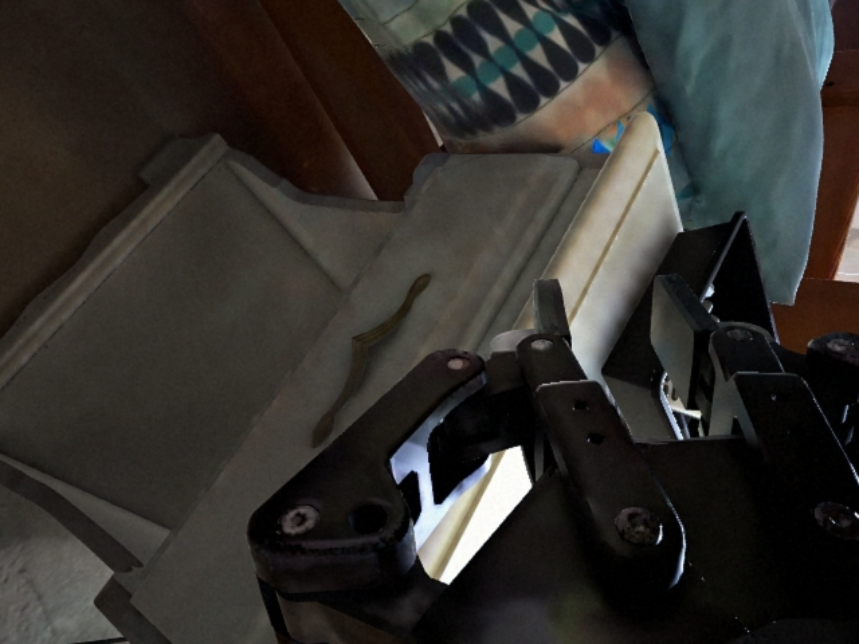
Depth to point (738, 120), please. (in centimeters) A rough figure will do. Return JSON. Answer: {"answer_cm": 47}
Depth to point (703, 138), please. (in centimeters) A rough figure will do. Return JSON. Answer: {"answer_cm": 48}
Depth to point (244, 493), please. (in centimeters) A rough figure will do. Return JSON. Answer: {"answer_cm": 37}
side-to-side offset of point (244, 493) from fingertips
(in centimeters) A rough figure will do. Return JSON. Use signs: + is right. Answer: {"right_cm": -19}
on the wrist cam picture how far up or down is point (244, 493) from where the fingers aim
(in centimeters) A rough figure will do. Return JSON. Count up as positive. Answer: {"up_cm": -19}
